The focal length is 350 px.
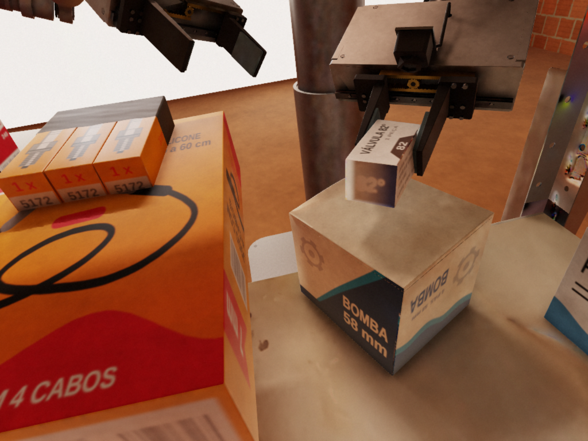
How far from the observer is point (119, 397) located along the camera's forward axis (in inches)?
3.97

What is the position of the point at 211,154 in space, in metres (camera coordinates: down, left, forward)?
(-0.040, 0.050, 0.214)

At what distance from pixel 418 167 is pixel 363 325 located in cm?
13.3

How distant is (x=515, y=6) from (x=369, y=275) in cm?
24.7

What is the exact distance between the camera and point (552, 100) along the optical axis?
1.311 feet

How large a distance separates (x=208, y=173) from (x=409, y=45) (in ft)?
0.584

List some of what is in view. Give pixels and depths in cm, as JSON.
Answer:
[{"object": "small box", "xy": [384, 169], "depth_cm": 23.0}]

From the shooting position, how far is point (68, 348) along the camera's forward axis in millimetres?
116

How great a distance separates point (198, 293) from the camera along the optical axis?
128 mm

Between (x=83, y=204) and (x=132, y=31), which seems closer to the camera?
(x=83, y=204)

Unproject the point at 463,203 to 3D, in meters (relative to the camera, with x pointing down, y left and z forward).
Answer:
(-0.014, -0.136, 0.284)

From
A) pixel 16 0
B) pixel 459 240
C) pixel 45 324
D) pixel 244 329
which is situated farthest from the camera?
pixel 16 0

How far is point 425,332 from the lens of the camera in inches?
11.49

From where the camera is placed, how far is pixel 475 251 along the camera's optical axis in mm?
282

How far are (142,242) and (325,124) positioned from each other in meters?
0.605

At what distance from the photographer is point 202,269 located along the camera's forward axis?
0.450ft

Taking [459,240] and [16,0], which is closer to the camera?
[459,240]

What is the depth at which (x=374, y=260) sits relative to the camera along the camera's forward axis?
9.63 inches
